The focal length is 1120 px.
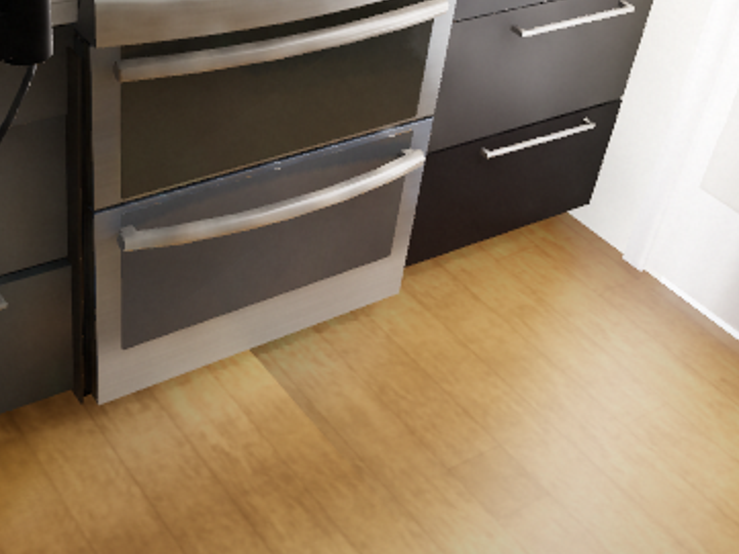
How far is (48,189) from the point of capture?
1876 mm

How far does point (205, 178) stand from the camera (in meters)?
2.014

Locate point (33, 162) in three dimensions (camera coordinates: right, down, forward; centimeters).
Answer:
(-56.4, -19.1, 182.6)

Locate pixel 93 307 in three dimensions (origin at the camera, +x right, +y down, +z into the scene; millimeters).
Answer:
(-515, 56, 2035)

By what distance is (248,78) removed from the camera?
1.919 metres

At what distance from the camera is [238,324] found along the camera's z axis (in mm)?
2292

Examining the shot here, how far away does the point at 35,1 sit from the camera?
0.613m

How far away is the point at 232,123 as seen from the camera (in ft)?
6.421

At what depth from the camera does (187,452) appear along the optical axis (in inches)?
85.77

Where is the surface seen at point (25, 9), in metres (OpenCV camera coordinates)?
(-0.194, -0.150, 0.612)

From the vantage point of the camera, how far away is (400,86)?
2.168 m

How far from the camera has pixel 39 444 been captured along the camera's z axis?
2137 millimetres
